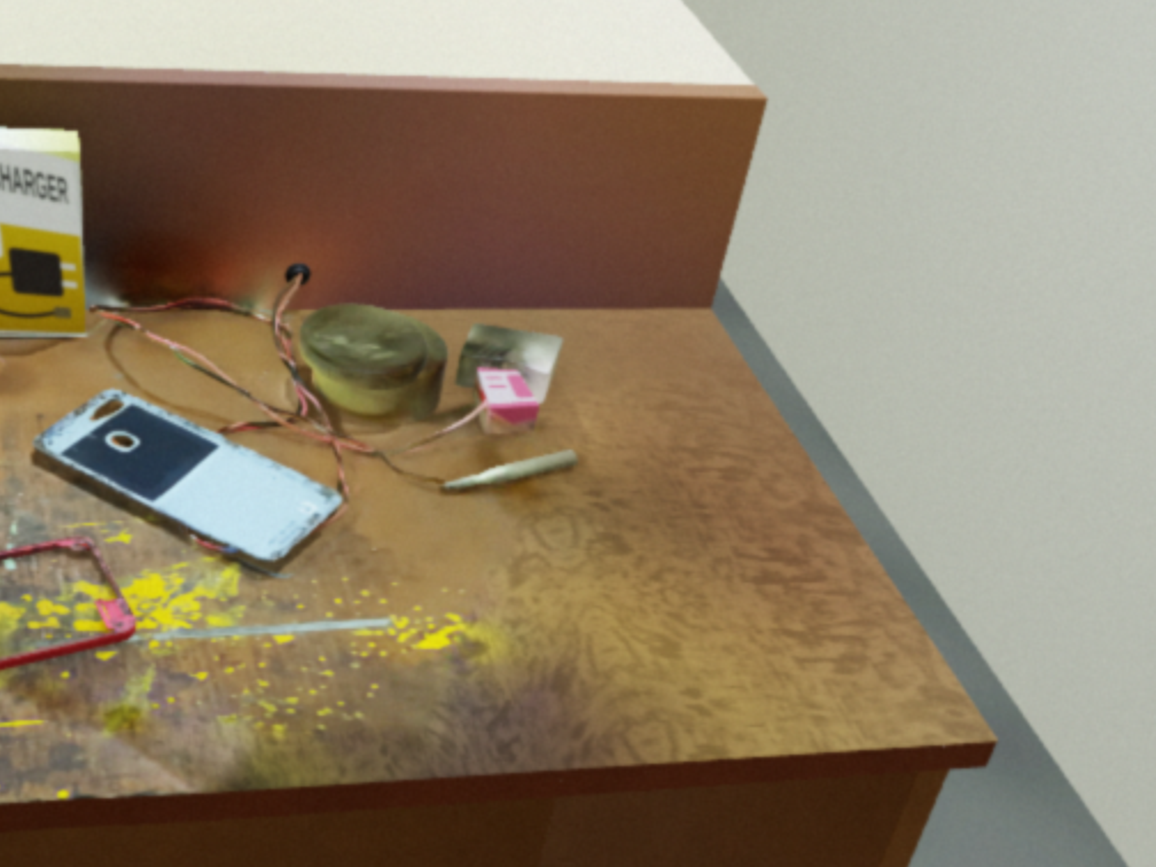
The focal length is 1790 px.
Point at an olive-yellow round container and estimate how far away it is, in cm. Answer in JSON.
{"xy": [354, 379], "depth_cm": 99.2}
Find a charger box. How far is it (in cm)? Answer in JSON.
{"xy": [14, 283], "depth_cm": 102.5}
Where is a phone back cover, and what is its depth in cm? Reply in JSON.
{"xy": [196, 496], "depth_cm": 93.3}
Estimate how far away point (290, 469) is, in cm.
95.9
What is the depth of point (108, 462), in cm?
94.7
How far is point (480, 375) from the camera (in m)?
1.04
